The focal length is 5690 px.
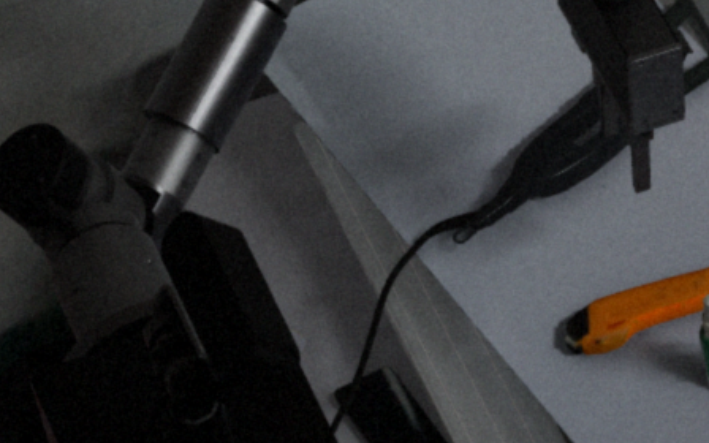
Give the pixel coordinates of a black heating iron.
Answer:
(557, 165)

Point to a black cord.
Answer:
[466, 217]

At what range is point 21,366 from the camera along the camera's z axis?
512.1cm

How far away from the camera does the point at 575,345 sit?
4.478 m

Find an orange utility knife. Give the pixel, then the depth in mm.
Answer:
(635,310), 4488 mm

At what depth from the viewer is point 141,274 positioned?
13.688 ft

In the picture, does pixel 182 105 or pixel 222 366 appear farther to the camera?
pixel 182 105

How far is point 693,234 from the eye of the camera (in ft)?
14.954

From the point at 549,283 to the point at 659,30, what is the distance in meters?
0.344

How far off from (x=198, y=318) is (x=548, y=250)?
2.528 feet

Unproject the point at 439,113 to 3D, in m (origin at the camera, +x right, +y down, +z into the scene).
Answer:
(0.070, -0.090, 4.694)

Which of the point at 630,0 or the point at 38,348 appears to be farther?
the point at 38,348

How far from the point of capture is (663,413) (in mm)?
4435

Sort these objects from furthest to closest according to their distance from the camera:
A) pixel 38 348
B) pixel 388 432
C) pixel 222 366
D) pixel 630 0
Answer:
1. pixel 38 348
2. pixel 388 432
3. pixel 630 0
4. pixel 222 366

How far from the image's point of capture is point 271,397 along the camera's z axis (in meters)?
3.830

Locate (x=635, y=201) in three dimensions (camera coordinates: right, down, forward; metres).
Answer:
(0.227, -0.016, 4.592)

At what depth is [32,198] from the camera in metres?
4.212

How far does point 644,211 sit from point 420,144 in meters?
0.209

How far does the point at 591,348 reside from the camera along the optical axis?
4.479 meters

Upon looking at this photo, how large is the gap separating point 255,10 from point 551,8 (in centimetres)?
49.0
